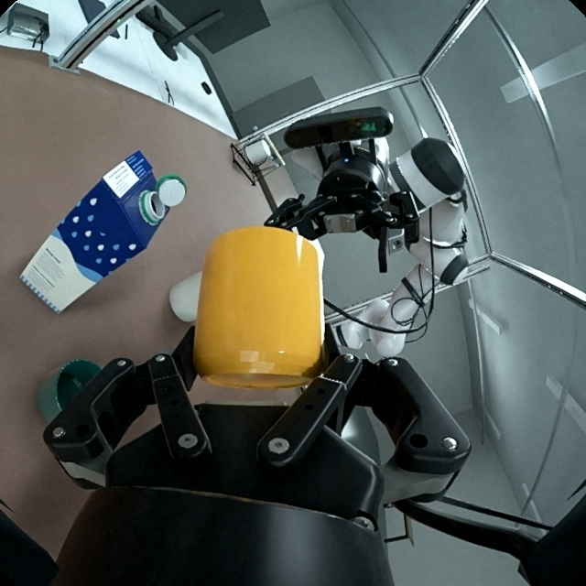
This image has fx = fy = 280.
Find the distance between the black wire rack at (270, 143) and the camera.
117.6 cm.
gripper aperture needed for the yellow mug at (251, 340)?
6.4 cm.
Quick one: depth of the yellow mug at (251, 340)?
11.4 cm.
